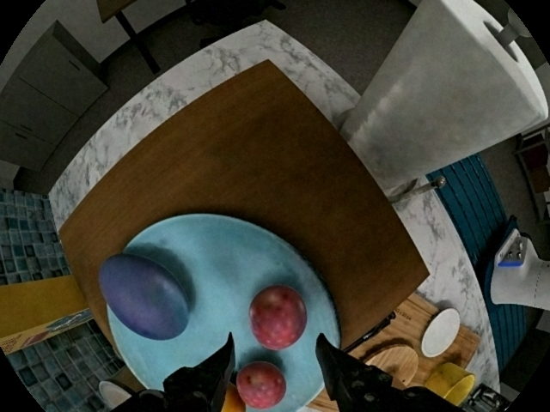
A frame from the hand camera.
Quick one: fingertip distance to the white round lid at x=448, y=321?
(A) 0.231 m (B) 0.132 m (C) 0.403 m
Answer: C
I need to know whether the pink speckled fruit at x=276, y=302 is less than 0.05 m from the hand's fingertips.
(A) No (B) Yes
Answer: B
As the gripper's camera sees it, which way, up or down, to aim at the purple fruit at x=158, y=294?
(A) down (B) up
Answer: B
